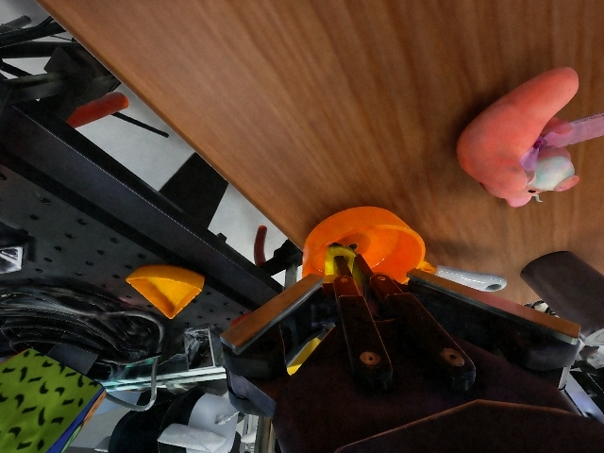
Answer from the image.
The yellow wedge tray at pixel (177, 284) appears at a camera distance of 22.3 centimeters.
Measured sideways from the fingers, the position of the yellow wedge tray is 16.2 centimeters left.
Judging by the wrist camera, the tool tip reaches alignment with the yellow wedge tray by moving down.
